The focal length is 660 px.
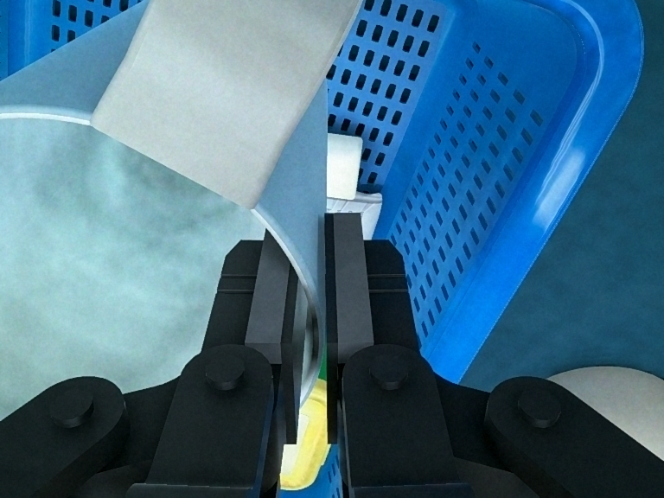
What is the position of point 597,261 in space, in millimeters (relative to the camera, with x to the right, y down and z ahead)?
(146, 7, 362)

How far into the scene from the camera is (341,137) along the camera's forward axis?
0.313 m

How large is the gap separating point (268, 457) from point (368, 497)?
2.7 centimetres

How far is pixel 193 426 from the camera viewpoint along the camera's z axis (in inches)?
3.11

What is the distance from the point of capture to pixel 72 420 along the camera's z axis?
78mm

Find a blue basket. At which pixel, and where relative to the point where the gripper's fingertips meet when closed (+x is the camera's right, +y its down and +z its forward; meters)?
(594, 40), offset (0.081, -0.067, 0.074)

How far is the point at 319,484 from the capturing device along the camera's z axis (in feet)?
1.306

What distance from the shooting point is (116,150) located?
19.0 centimetres

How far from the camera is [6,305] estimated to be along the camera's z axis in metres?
0.143

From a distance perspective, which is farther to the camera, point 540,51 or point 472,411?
point 540,51

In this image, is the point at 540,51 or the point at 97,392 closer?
the point at 97,392

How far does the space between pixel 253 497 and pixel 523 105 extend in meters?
0.199

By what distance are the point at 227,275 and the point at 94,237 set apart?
74 mm

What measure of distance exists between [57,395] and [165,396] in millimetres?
14

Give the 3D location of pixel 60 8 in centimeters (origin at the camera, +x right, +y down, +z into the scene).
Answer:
(-12.8, -11.3, 30.9)

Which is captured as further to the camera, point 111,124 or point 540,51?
point 540,51

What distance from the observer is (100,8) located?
0.993ft

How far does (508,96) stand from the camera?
248 millimetres
